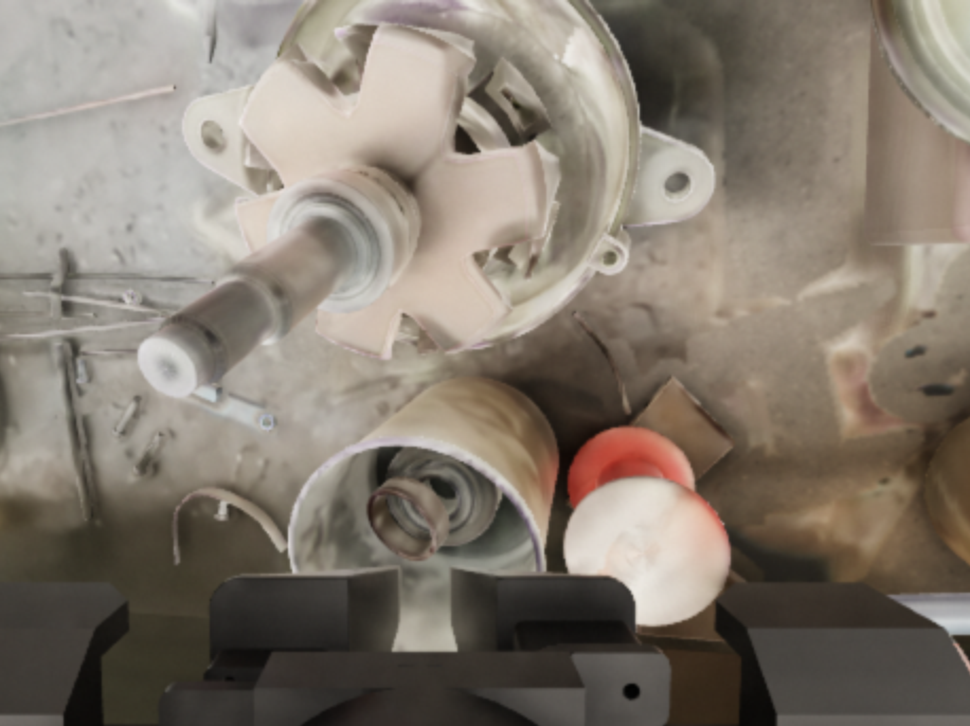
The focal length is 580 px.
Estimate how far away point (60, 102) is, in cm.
30.6
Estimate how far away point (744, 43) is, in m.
0.22
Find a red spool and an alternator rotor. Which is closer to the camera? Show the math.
Red spool: pixel (687, 551), depth ~ 19.7 cm
Alternator rotor: pixel (445, 170), depth ~ 15.6 cm
Compare the depths: 15.6 < 19.7
Closer: alternator rotor
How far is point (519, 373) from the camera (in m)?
0.27
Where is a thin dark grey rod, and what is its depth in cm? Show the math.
Position in the image: (79, 462)
Opposite edges: (57, 343), (88, 520)
Size in pixels = sqrt((88 - 57)**2 + (520 - 343)**2) = 180 px
Physical size ~ 11.0 cm
Distance = focal length * physical size / size in pixels = 580 * 11.0 / 180 = 35.4 cm
